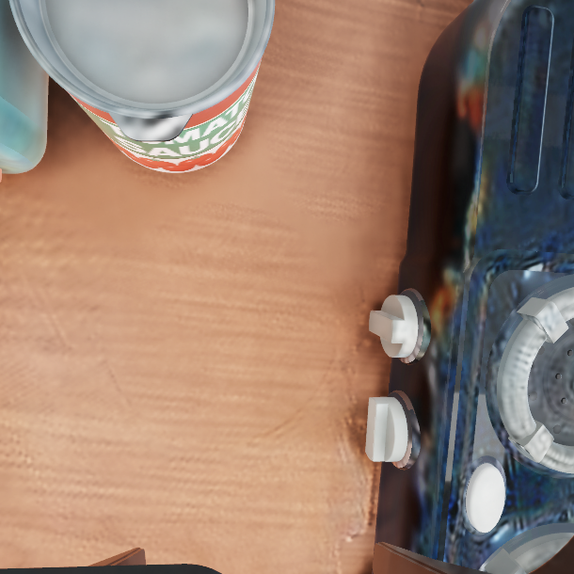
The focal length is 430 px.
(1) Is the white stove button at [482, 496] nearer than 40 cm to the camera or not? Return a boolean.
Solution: True
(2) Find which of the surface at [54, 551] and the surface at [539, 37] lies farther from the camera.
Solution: The surface at [54, 551].
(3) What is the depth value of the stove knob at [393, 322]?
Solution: Around 18.4 cm.
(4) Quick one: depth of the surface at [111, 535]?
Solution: Around 20.0 cm.
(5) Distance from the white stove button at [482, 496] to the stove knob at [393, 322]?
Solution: Around 8.1 cm.
